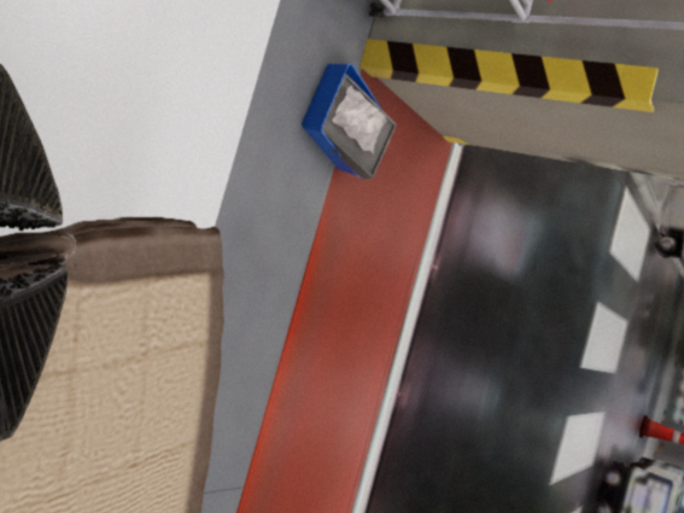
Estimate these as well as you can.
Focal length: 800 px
> Give me the depth of point (66, 354).
Roughly 221 mm.
> I'm trying to tell which is farther from the camera, point (27, 353) or the container @ (346, 126).
The container @ (346, 126).
> Point (276, 248) — depth?
Roughly 2112 mm.
> please estimate depth for point (266, 279)
Roughly 2101 mm.
> Tell me the distance from the viewpoint to point (246, 121).
Roughly 1868 mm.
> Which is farther from the spot the photo was taken from, point (107, 175) or point (24, 419)?
Point (107, 175).
